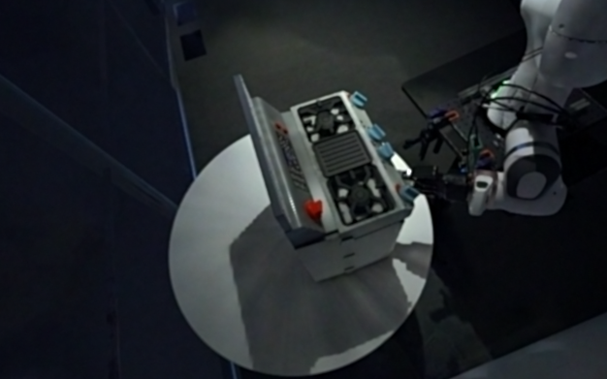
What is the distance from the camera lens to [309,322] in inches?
34.79

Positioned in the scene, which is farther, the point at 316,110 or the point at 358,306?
the point at 358,306

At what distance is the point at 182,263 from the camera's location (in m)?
1.040

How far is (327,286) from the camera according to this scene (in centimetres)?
92.3

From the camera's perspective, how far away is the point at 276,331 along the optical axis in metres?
0.887

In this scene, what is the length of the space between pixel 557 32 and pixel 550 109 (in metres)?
0.113

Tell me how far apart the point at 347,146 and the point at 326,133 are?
3.48 inches

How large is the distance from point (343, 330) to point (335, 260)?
0.802ft

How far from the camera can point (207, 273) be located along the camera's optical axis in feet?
3.306

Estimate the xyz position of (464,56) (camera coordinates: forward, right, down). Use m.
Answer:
(1.139, 0.633, -0.519)

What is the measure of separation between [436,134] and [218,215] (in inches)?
33.22

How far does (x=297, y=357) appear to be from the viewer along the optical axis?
847mm

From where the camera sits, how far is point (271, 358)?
857mm

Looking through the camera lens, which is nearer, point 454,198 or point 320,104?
point 454,198

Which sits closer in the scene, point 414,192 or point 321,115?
point 414,192

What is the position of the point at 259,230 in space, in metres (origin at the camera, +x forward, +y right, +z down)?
(1.050, -0.153, 0.144)

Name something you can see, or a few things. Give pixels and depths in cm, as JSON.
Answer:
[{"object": "grey toy kitchen stove", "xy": [310, 186], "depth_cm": 67.3}]

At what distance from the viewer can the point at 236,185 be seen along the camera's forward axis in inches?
45.30
